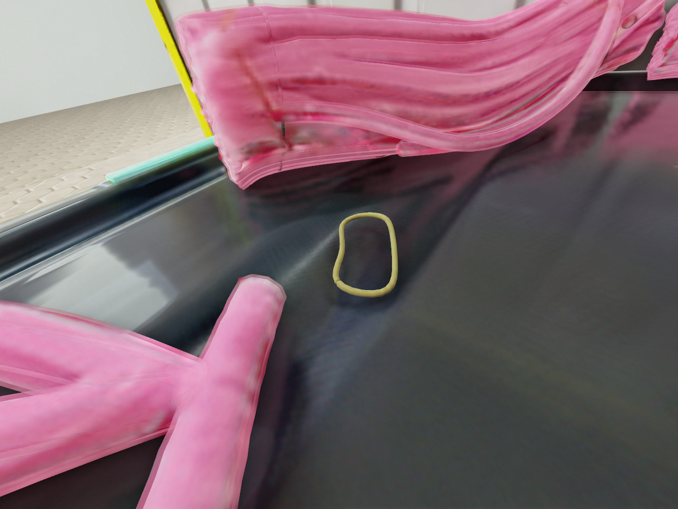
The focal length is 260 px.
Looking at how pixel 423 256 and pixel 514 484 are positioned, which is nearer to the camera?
pixel 514 484

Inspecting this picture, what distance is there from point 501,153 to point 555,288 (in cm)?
8.7

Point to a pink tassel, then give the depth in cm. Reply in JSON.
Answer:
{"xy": [179, 394], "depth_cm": 4.1}

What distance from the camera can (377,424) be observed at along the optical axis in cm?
4.6

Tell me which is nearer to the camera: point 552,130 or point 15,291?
point 15,291

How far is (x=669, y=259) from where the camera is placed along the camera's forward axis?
0.066 metres

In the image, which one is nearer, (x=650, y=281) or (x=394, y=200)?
(x=650, y=281)

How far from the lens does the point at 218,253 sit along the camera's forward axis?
8.9cm

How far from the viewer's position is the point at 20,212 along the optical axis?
120.8 cm

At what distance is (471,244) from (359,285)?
3.6cm

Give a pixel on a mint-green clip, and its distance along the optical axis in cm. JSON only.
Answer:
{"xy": [162, 158], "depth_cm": 15.5}

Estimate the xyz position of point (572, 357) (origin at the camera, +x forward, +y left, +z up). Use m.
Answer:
(0.051, -0.046, -0.020)

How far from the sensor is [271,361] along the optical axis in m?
0.061

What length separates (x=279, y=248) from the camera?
90mm

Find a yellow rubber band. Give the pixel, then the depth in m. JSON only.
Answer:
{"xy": [393, 238], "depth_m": 0.080}

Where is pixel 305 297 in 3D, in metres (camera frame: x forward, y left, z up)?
(0.075, 0.010, -0.012)

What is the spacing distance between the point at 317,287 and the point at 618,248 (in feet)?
0.274

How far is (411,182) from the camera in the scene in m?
0.120

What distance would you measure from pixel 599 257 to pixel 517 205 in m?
0.029

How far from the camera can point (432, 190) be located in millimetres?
112
